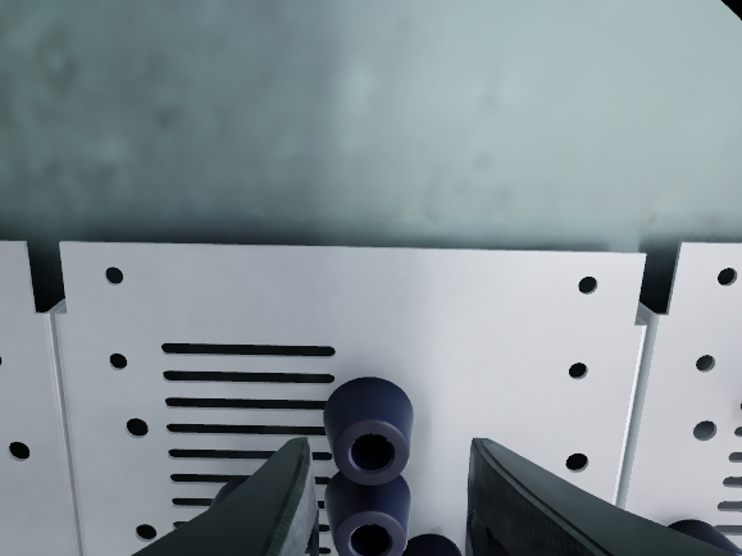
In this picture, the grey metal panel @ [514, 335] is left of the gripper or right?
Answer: right
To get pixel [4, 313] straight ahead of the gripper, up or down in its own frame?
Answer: up
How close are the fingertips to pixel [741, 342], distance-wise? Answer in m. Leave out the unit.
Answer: 0.075
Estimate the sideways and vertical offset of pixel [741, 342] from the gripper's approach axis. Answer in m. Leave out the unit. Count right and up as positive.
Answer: [0.070, 0.015]
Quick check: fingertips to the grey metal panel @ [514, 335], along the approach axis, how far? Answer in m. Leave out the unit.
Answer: 0.021
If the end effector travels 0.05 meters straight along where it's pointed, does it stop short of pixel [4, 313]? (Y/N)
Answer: N
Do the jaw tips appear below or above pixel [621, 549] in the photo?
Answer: above
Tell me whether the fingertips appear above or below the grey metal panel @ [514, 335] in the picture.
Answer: below
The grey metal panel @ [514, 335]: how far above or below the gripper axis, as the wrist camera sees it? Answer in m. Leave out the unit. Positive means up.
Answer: 0.016
